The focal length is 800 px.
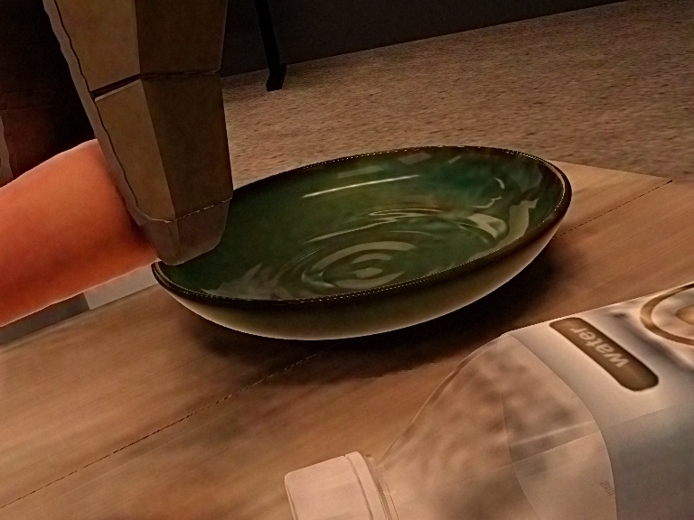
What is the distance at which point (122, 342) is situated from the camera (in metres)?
0.386

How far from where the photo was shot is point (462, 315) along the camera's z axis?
1.143ft

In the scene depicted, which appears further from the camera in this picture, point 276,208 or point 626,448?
point 276,208

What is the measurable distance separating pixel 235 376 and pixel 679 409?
200mm

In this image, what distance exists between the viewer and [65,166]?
0.208 meters

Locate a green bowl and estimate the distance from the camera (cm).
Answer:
(351, 250), 42.0 cm

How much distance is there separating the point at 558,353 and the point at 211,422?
0.511 feet

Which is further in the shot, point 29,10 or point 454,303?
point 454,303

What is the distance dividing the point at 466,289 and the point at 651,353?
0.118 metres

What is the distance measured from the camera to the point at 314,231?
0.449 m

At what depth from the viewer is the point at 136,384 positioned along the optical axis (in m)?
0.344

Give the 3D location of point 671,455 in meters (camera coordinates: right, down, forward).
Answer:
(0.071, 0.043, 0.175)

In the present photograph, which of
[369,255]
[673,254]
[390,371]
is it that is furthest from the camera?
[369,255]

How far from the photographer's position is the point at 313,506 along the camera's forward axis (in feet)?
0.592

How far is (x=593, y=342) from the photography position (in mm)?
197

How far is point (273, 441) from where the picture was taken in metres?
0.285

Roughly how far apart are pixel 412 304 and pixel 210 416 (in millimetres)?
90

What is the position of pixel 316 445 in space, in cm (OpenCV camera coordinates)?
(-1.1, 6.5, 27.8)
